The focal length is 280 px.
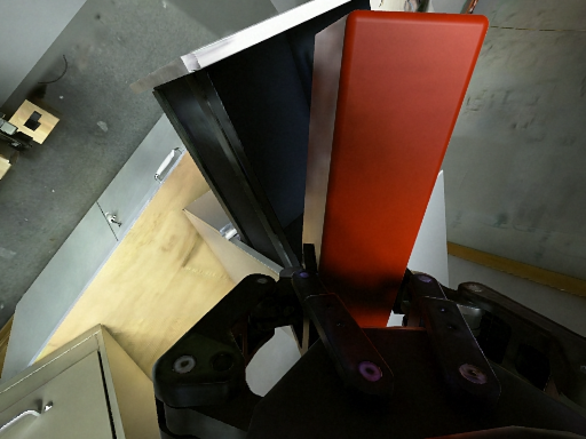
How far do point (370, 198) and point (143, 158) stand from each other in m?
1.408

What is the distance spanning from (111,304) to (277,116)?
770mm

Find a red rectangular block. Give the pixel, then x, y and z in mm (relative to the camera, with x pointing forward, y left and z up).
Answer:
(370, 220), at (110, -31, 0)

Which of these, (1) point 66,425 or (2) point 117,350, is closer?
(1) point 66,425

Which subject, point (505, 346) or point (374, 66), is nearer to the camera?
point (374, 66)

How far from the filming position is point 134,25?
4.692 feet

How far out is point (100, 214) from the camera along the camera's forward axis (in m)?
1.240

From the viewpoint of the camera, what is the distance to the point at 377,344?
0.086m

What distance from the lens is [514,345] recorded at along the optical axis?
3.94 inches

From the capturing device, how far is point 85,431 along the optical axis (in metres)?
0.564

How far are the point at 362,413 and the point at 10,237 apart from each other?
1.872 m

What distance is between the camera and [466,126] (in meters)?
1.411

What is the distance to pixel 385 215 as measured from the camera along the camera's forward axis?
0.109 meters

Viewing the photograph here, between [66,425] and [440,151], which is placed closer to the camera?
[440,151]

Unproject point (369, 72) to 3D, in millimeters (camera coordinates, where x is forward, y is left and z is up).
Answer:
(83, -23, 44)

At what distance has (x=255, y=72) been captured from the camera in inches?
23.36

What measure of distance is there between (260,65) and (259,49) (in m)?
0.030

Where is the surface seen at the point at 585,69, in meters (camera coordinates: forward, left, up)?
(1.191, -1.259, 0.648)
